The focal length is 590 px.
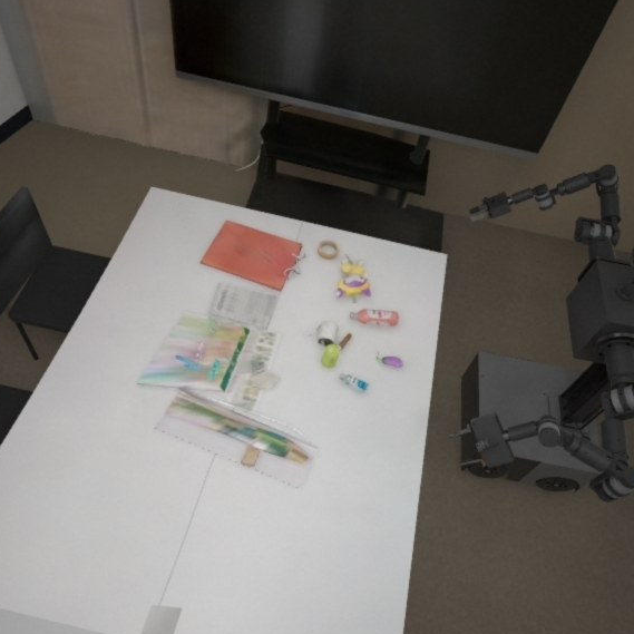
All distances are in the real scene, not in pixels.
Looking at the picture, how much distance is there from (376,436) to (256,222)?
3.824ft

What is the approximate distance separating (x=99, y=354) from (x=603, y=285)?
1.90 m

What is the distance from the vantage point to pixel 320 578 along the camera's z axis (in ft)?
6.30

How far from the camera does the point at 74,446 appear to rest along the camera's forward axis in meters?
2.06

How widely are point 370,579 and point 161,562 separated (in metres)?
0.68

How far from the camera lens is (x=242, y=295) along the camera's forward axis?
251.4 centimetres

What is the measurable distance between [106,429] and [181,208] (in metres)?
1.13

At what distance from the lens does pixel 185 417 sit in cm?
216.7

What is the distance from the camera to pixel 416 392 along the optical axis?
2357mm

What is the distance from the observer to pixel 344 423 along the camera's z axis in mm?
2242

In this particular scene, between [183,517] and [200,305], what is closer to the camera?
[183,517]

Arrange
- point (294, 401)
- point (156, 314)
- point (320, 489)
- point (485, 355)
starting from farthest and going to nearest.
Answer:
1. point (485, 355)
2. point (156, 314)
3. point (294, 401)
4. point (320, 489)

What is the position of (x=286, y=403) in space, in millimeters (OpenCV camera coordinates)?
(-116, 332, 2259)

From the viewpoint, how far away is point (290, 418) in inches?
87.66

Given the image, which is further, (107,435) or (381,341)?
(381,341)

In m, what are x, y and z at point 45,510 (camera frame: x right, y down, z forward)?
(-0.896, 0.638, 1.930)

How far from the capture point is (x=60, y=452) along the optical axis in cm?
204.4
